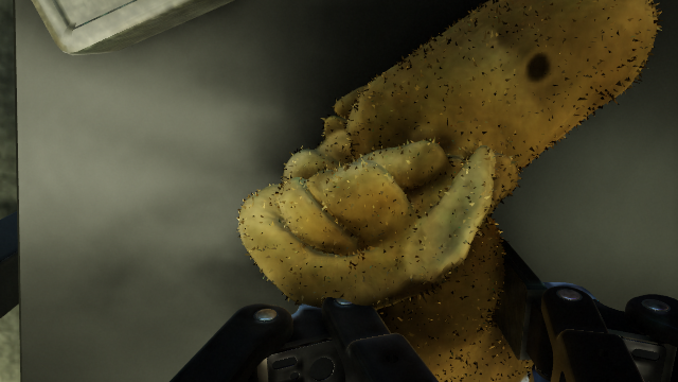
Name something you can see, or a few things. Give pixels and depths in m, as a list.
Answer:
- brown moose (392,207): 0.118 m

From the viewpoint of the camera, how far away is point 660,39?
0.172 metres

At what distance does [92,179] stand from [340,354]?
0.398ft

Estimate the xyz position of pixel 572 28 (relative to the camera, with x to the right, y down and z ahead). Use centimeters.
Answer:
(5.3, -3.7, 11.8)

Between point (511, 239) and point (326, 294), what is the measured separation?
94mm

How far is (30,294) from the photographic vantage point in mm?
195

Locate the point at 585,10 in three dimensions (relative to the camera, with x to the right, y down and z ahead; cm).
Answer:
(5.6, -4.1, 11.7)

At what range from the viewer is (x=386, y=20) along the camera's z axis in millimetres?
169

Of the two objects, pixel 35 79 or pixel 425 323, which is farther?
pixel 35 79

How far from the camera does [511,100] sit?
0.403 feet

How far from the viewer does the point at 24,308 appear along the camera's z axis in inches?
7.75

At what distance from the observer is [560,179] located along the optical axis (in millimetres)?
185

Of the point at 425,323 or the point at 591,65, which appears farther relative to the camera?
the point at 425,323

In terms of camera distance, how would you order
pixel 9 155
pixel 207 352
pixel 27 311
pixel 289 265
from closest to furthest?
pixel 207 352, pixel 289 265, pixel 27 311, pixel 9 155

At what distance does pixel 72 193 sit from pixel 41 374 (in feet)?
0.257

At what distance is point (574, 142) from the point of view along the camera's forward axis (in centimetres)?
18.1

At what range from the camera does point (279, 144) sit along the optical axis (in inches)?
7.10
